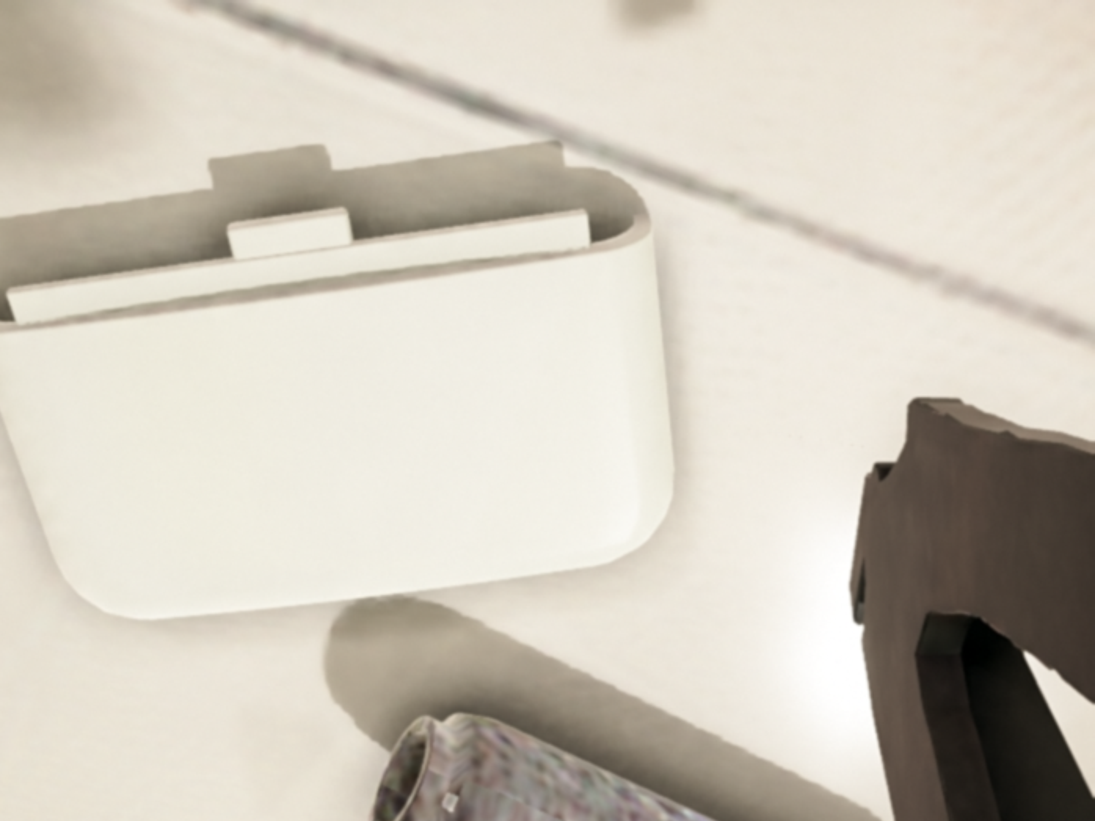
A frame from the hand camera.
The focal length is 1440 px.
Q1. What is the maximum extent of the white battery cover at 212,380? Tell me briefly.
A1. 0.052 m end to end.

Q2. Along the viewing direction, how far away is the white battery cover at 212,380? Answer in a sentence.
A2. I'd say 0.111 m.

